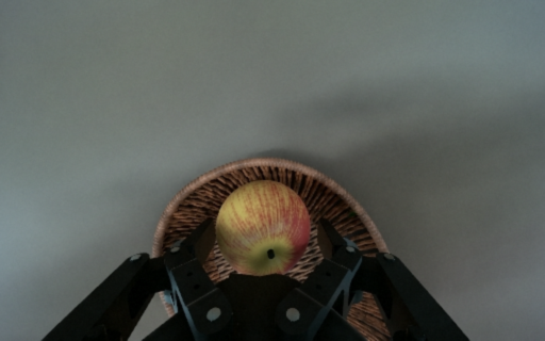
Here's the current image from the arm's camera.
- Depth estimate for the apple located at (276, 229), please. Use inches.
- 4.3 inches.
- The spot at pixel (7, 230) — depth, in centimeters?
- 18.6 centimeters.
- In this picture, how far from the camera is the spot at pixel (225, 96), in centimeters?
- 16.0 centimeters.
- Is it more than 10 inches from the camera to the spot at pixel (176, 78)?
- No.
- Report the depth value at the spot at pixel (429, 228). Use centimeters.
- 18.8 centimeters.
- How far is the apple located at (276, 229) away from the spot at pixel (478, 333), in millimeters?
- 317 millimeters.
